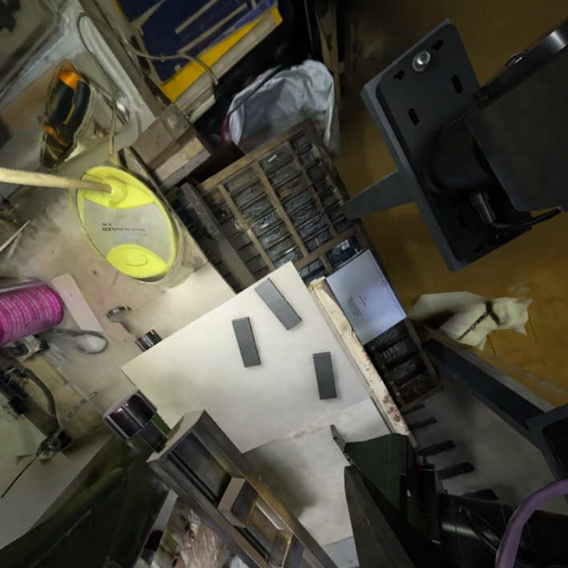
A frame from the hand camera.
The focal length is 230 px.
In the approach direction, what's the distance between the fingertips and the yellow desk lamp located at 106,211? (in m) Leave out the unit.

0.255

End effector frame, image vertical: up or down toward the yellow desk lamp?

up

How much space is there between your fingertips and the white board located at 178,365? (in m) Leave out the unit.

0.267

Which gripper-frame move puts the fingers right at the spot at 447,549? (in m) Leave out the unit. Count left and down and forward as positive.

[-0.174, +0.134, +0.125]

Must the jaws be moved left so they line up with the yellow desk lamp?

Yep.

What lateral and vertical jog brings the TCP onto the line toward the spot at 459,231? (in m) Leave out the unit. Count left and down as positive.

[-0.207, -0.163]

